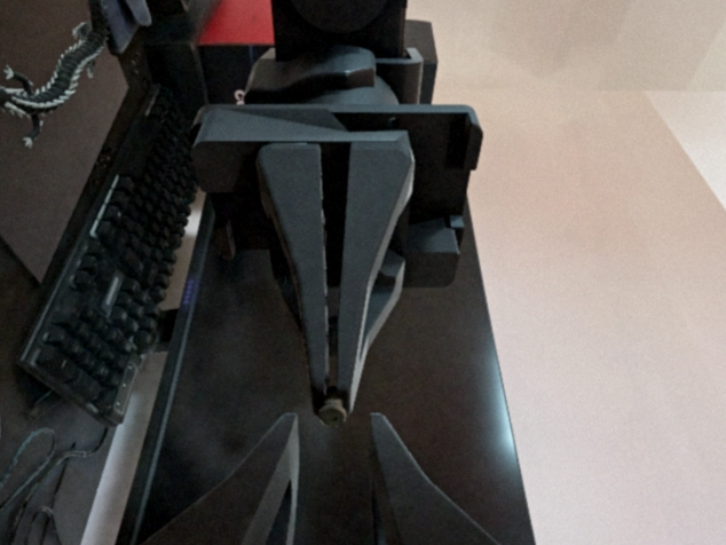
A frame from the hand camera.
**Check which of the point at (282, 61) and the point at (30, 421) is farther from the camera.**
The point at (30, 421).

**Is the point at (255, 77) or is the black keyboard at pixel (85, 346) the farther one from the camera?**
The black keyboard at pixel (85, 346).

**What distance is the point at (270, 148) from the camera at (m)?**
0.158 meters.

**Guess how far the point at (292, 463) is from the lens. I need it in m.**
0.110 meters.

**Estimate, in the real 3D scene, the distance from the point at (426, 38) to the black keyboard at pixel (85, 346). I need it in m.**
0.629 meters.

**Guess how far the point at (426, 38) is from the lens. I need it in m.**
0.771 meters.

